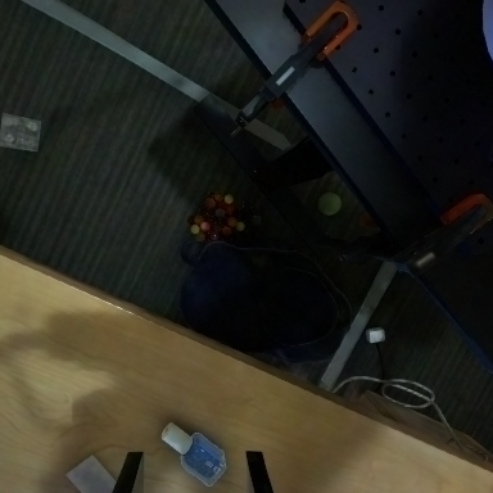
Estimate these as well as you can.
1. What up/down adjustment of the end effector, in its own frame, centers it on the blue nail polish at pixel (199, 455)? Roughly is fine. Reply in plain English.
The TCP, moving up or down in the gripper's own frame to center on the blue nail polish at pixel (199, 455), needs to go 0.10 m down.
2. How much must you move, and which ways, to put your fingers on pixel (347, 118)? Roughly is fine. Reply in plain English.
Shift 0.14 m to the right, 0.23 m up and 0.17 m forward.
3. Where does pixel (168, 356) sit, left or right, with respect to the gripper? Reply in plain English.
The answer is left.
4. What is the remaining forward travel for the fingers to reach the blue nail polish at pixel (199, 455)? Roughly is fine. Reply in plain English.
Looks like 0.18 m.
